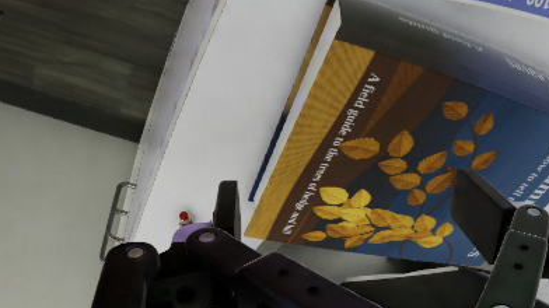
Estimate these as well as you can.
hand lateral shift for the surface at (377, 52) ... right: 2.8 cm
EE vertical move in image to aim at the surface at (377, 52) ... up
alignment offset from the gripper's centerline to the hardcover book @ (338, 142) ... right: 1.5 cm / down: 1.4 cm
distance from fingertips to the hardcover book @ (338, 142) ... 9.0 cm
